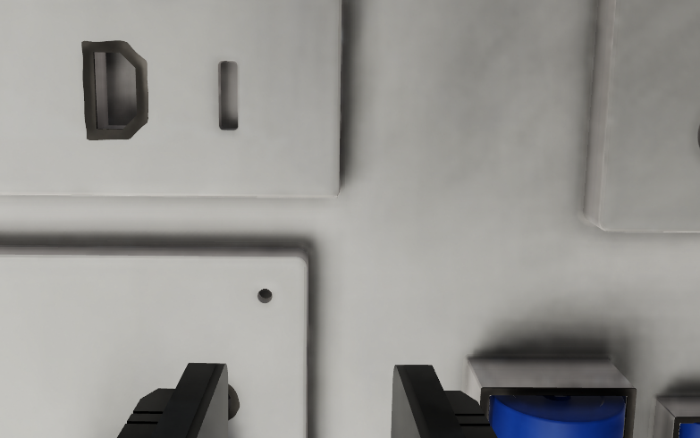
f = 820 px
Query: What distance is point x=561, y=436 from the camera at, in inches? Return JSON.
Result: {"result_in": 7.6}
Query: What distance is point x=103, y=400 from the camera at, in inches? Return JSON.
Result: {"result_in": 8.4}
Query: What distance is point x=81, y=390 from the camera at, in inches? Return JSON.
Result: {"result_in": 8.4}
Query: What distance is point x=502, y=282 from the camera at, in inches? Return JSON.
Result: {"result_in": 8.7}
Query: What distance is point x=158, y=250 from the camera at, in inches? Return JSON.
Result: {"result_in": 8.3}
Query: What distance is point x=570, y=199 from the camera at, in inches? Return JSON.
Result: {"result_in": 8.5}
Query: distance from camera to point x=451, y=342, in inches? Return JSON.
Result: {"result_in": 8.8}
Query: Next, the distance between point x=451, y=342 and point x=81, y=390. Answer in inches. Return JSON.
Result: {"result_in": 3.9}
